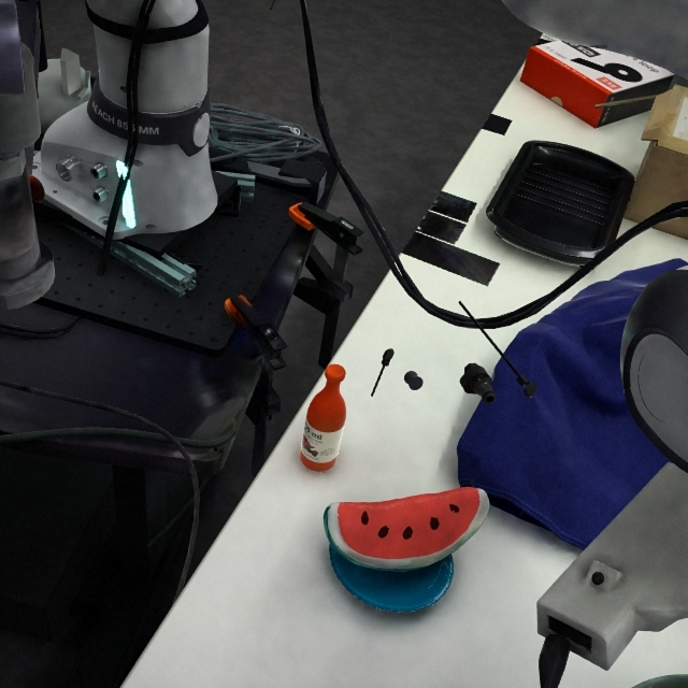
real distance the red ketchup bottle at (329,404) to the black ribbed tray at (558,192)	57 cm
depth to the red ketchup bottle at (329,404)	68 cm
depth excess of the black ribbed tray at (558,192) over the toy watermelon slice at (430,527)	46 cm
